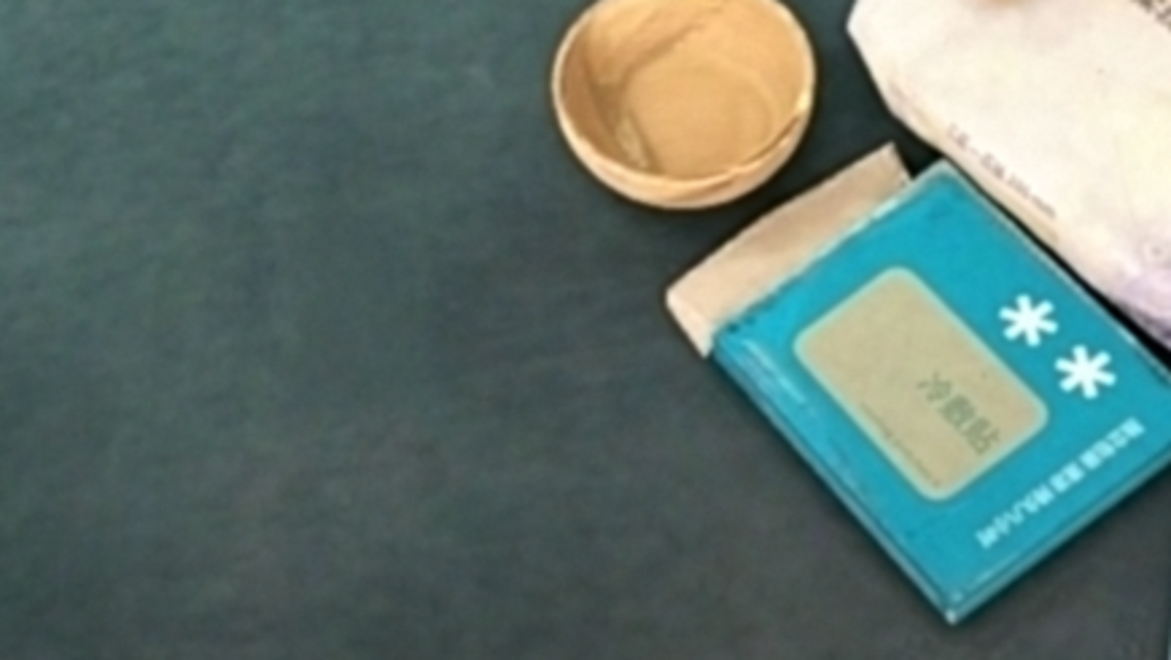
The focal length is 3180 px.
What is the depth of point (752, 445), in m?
1.350
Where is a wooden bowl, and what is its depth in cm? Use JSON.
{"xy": [701, 84], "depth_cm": 145.9}
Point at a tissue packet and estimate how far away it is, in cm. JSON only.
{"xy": [1070, 98], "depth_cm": 138.7}
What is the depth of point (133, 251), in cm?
144.2
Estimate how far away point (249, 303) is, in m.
1.419
